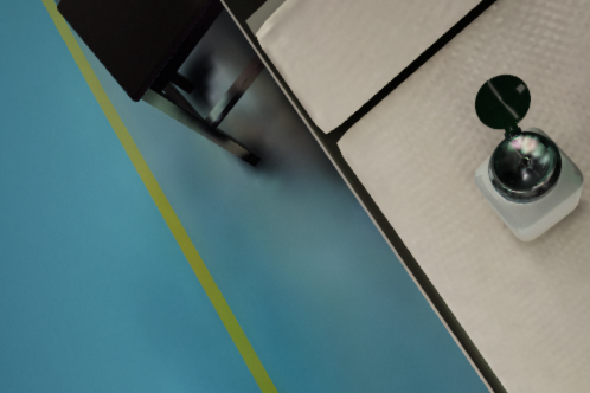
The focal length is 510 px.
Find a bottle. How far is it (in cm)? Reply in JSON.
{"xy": [514, 187], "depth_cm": 31.9}
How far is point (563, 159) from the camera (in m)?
0.338
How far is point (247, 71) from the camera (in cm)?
121.1
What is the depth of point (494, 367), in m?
0.438
